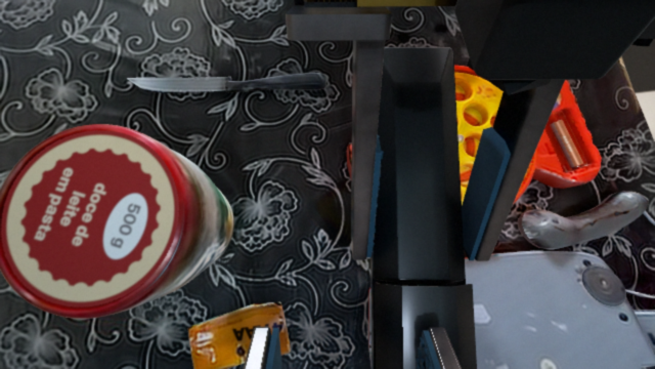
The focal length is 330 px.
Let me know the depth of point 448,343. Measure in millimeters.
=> 112
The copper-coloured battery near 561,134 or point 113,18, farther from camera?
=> point 113,18
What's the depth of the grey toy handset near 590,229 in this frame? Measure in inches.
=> 10.7
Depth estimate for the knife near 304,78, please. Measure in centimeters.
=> 31.6
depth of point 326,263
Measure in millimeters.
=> 299
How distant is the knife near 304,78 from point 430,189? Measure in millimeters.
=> 213
